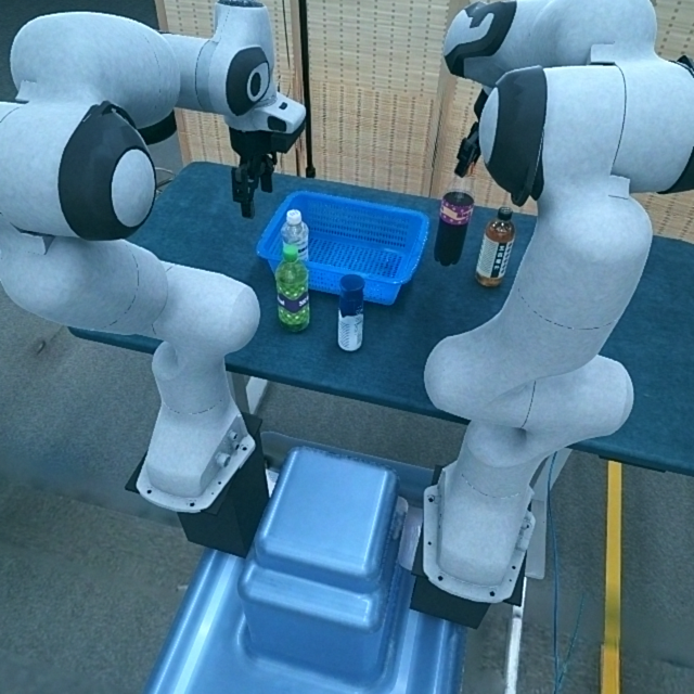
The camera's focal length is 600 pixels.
the blue basket at (272, 242) ↔ the green bottle at (288, 312) distance (centimetres) ... 21.8
depth to the blue basket at (272, 242) (centimetres) ... 136.4
the surface at (637, 69)-to-surface at (396, 380) depth gap (centimetres) ... 68.4
